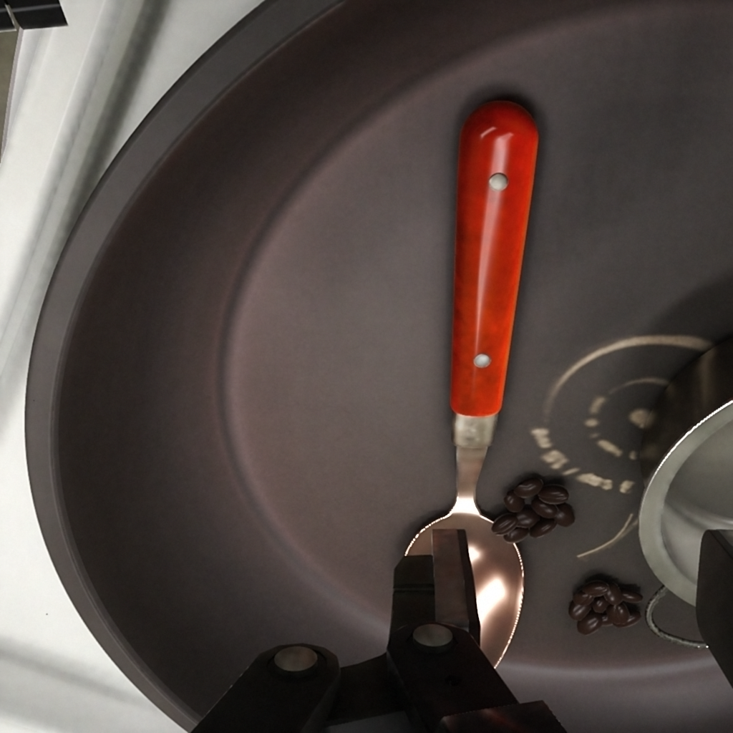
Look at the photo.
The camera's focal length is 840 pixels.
left or right of the gripper, the red spoon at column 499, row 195? Return JSON.
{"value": "left"}

Quick one: gripper-relative move to the surface at column 338, row 132, all three components? Report lengths in millimetres. Return JSON. Use signs: + is right and up and forward.
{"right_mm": -50, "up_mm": 84, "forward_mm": 55}

Which is in closer range of the fingertips, the surface at column 270, row 614 or the surface at column 565, row 268? Return JSON.
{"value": "surface at column 565, row 268"}

The red spoon: how far above or below the gripper axis, as the wrist camera sees it? Report lengths in millimetres. Return JSON. Count up as positive.
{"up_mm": 70}

